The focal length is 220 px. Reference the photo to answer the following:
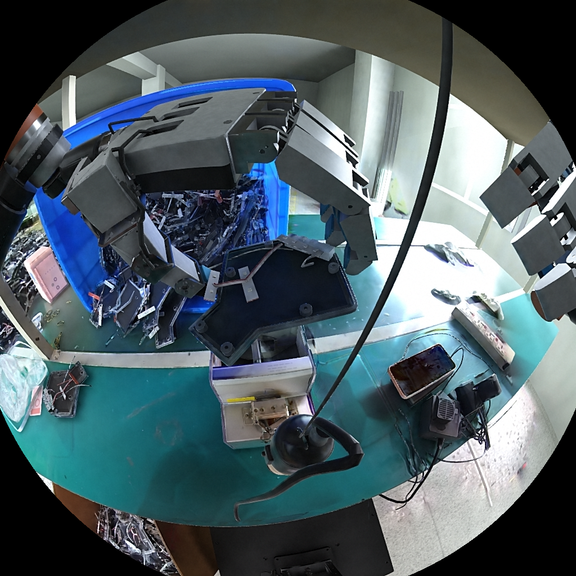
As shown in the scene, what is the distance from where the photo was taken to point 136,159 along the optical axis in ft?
0.30

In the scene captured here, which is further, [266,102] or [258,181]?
[258,181]

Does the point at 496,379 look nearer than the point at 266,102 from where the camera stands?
No

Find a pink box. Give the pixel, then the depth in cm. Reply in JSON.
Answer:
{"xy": [49, 284], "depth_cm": 44.1}

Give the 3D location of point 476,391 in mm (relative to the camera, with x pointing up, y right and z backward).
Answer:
(-206, 376, -277)

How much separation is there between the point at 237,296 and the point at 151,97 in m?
0.34

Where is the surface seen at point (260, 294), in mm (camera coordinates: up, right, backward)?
(-6, -25, -193)

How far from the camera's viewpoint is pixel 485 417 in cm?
25.8

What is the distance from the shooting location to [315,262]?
0.702 feet

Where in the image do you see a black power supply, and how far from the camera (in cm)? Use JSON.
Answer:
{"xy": [442, 422], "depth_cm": 25.9}

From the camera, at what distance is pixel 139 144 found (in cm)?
8.8

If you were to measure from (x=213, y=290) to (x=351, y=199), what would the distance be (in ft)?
0.42

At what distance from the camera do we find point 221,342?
15.9cm

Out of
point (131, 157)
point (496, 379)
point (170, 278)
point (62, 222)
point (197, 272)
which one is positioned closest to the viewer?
point (131, 157)

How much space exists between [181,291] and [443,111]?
190 mm

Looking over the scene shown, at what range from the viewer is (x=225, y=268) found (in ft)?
0.72

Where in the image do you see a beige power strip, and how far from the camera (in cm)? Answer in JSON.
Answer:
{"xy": [484, 337], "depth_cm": 42.0}

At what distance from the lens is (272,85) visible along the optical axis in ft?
0.71

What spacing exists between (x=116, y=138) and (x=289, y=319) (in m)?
0.21

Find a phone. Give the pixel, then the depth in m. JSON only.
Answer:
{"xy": [410, 376], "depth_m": 0.347}

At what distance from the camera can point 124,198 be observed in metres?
0.09
